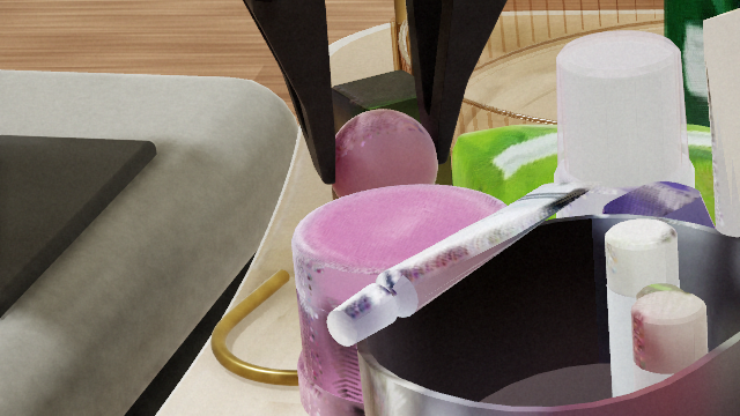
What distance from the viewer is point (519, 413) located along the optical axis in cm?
60.4

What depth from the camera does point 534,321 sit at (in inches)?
27.82

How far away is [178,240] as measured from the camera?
1294mm

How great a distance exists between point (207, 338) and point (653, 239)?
709 millimetres

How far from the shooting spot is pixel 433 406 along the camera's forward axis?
0.615 metres

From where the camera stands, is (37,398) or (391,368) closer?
(391,368)

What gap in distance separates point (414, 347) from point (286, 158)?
29.60 inches

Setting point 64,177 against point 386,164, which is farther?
point 64,177

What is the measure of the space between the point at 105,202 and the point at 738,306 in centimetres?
64.4

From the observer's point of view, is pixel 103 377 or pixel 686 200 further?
pixel 103 377

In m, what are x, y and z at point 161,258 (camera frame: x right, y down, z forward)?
(-0.100, 0.024, 1.274)

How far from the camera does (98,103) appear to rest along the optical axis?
1.422m

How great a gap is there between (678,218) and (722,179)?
0.160 feet

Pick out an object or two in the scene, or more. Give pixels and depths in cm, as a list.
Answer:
- small white tube [405, 282]: 64.9 cm

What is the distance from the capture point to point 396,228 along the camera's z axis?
748 millimetres

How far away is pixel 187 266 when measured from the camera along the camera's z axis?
1.295 metres

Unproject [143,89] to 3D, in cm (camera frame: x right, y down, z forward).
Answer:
(-12.2, -6.4, 143.6)

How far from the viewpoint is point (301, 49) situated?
0.767 meters
